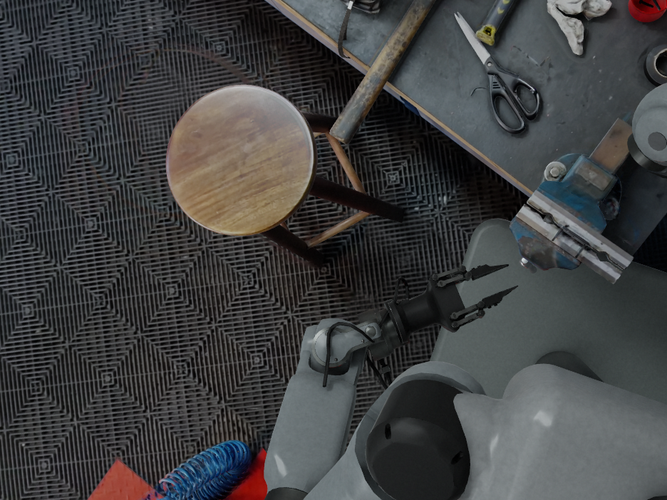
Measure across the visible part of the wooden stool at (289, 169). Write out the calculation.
True size ≈ 27.9 cm
Edge pixels: (266, 237), (309, 111)
Apparent size = sqrt((309 - 266)^2 + (237 - 111)^2) = 133 px
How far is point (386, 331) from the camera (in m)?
1.191
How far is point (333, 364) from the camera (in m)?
1.157
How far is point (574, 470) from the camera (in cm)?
68.4
